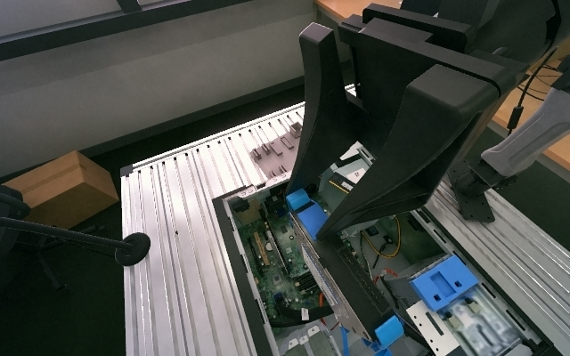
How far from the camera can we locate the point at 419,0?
1009 mm

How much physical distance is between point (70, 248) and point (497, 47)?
6.846 feet

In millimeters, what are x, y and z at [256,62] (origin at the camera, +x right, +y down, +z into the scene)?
(-262, -1044, 1777)

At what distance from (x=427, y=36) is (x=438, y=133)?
0.122 ft

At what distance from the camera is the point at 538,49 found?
9.4 cm

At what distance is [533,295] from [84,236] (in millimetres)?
999

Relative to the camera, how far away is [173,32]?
1.361 meters

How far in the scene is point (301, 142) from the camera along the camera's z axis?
0.146m

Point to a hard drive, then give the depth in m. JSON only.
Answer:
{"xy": [360, 298], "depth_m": 0.130}

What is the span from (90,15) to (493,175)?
1980 millimetres

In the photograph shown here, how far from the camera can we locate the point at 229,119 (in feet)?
6.342

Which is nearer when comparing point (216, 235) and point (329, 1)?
point (216, 235)

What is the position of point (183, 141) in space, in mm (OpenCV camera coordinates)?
(-943, -342, 1815)

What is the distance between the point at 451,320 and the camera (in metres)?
0.279

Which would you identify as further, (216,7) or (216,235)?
(216,7)

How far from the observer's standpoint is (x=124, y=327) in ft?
3.634

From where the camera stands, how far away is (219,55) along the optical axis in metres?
1.601

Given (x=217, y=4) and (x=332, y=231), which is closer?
(x=332, y=231)
